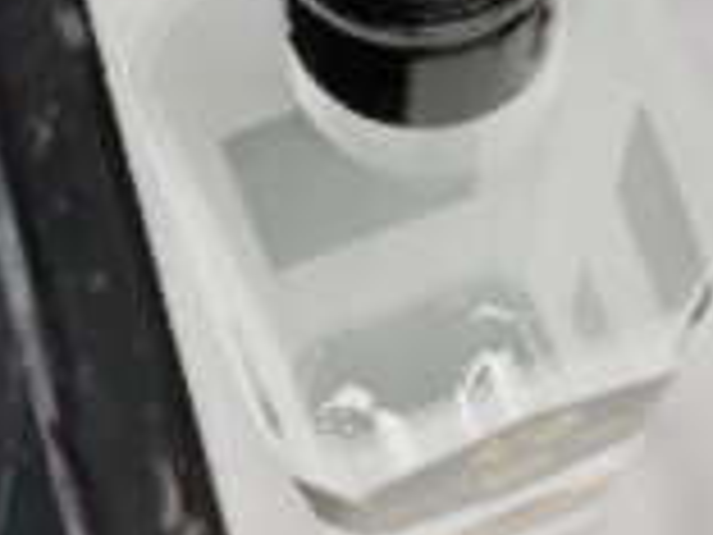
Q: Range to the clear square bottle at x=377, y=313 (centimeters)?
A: 20.9 centimeters.
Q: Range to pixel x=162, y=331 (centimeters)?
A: 43.5 centimeters.
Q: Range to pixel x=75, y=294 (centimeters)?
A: 43.9 centimeters.
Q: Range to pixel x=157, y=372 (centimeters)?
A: 43.2 centimeters.
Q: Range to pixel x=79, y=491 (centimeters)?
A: 42.5 centimeters.
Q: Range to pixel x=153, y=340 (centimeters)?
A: 43.4 centimeters.
